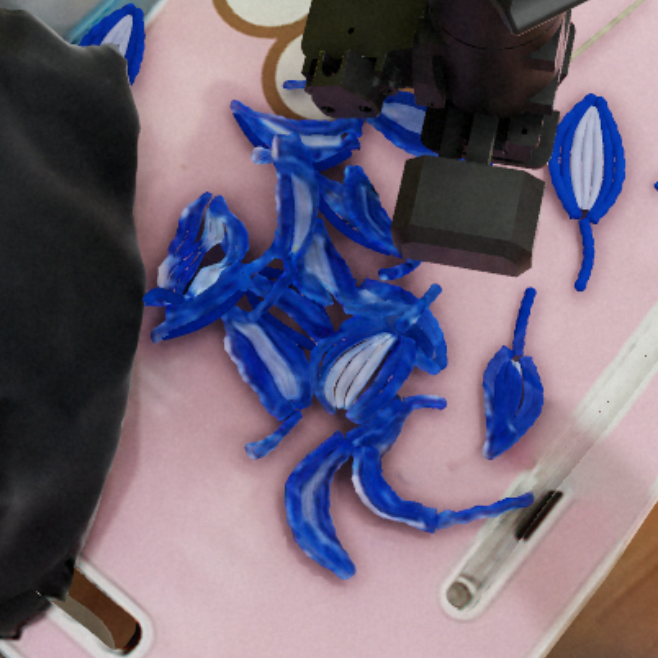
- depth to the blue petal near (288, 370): 89.4 centimetres.
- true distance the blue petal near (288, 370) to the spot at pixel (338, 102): 17.9 centimetres.
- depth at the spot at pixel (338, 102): 76.3 centimetres.
